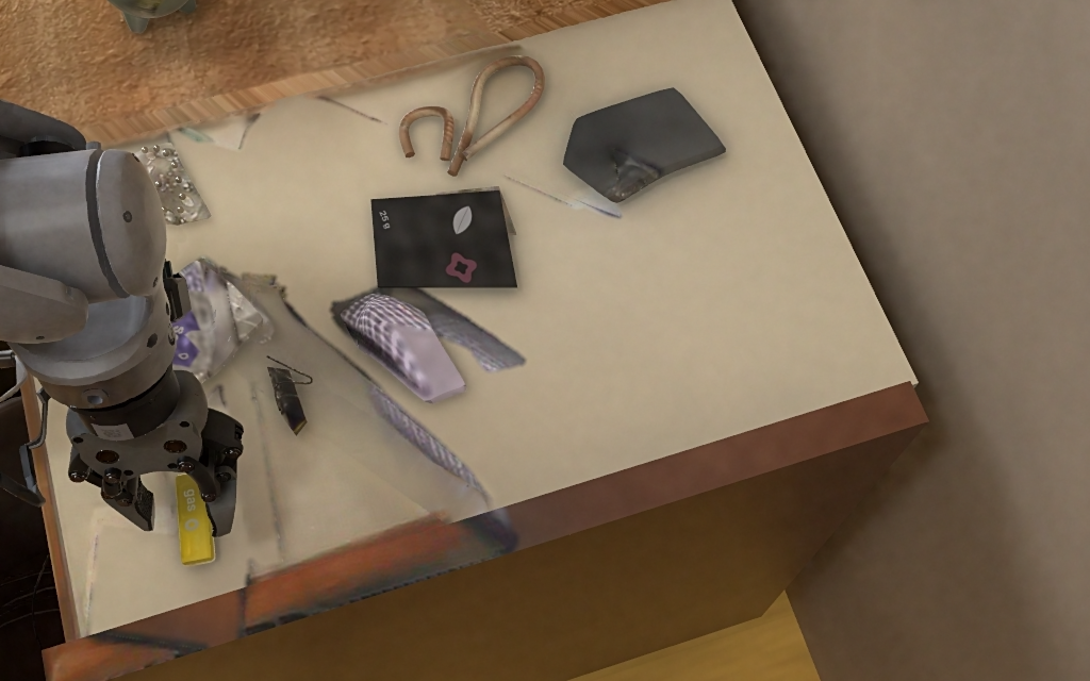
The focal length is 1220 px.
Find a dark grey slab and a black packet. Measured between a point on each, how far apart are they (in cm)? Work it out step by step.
Dark grey slab: pixel (623, 133), depth: about 91.1 cm
Black packet: pixel (436, 251), depth: about 88.1 cm
Gap across the image: about 16.4 cm
Depth gap = 91.1 - 88.1 = 3.0 cm
Total distance = sqrt(gap across the image^2 + depth gap^2) = sqrt(16.4^2 + 3.0^2) = 16.7 cm
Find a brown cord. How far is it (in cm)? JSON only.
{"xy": [484, 139], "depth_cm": 91.7}
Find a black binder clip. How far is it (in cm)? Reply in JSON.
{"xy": [290, 394], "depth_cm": 84.1}
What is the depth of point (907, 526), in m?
1.04
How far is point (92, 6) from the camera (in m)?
0.97
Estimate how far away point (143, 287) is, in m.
0.60
